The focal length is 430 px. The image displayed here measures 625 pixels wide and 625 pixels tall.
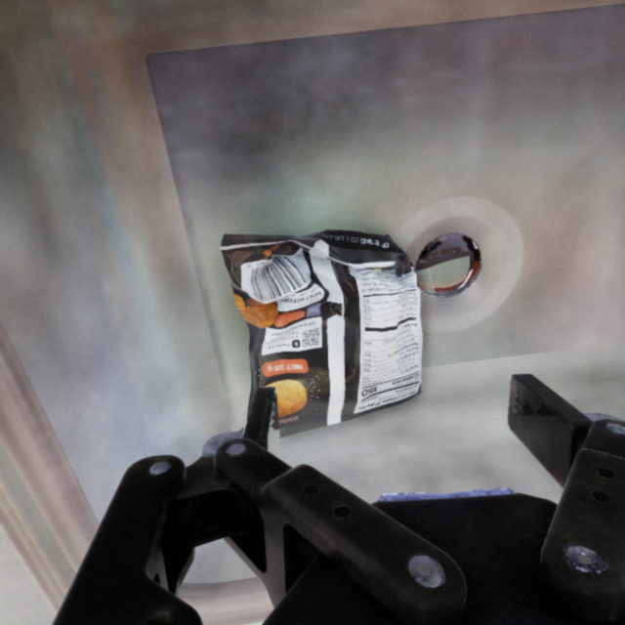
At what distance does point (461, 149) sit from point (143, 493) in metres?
0.230

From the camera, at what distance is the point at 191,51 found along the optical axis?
20.7cm

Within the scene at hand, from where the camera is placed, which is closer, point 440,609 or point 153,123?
point 440,609

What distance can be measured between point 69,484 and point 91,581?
12.9 cm

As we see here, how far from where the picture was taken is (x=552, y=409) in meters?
0.129

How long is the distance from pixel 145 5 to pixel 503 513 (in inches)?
9.36

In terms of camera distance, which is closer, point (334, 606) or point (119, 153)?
point (334, 606)

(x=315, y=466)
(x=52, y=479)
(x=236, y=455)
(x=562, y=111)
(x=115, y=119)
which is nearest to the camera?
(x=236, y=455)

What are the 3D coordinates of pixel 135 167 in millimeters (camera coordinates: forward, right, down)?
(225, -92, -76)

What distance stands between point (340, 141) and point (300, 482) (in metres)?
0.192

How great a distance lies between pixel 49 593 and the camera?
0.658 ft

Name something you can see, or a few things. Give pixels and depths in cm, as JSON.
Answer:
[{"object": "snack packet", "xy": [322, 337], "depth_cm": 24.9}]

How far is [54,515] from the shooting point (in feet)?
0.594

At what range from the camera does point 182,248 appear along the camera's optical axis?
25.0cm

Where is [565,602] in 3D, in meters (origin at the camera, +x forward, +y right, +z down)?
(0.065, 0.038, 0.044)

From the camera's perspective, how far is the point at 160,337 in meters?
0.263

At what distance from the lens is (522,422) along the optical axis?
14.7 cm

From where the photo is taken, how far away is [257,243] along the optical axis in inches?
8.15
